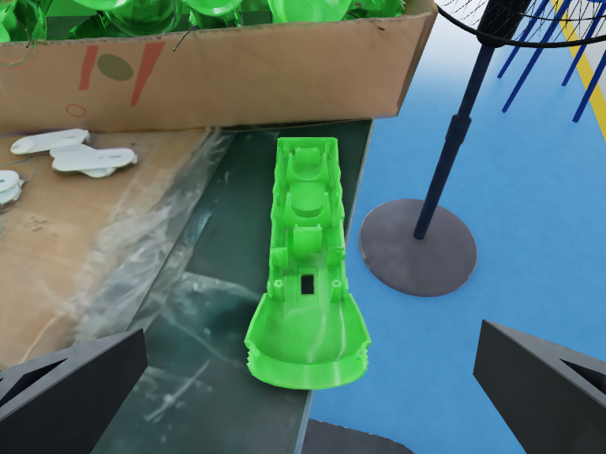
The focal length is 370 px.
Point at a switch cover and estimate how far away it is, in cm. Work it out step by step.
Position in the image: (53, 139)
Edges: (11, 147), (89, 134)
Size in pixels = sqrt((89 - 11)**2 + (147 - 134)**2) = 79 px
True size ~ 5.1 cm
Depth = focal length * true size / size in pixels = 370 * 5.1 / 79 = 23.9 cm
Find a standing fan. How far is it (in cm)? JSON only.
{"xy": [428, 258], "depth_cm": 104.2}
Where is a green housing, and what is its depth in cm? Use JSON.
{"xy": [302, 241], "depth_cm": 20.3}
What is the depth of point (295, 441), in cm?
16.2
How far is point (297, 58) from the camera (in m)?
0.239
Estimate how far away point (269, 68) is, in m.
0.242
